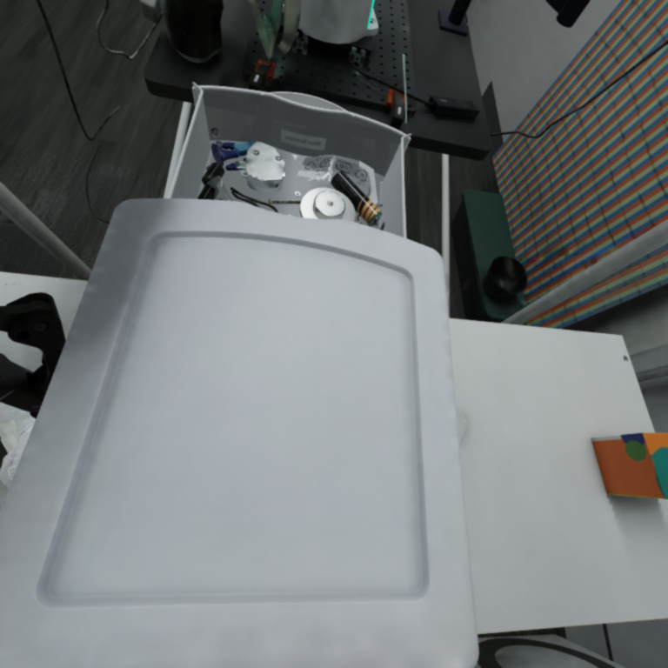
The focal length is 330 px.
* **depth to the black bowl at column 513, row 275:** 119.8 centimeters
* **Euclidean the black bowl at column 513, row 275–the surface at column 78, row 655:** 135.0 centimeters
* **camera-to-surface at column 78, row 655 distance:** 10.7 centimeters
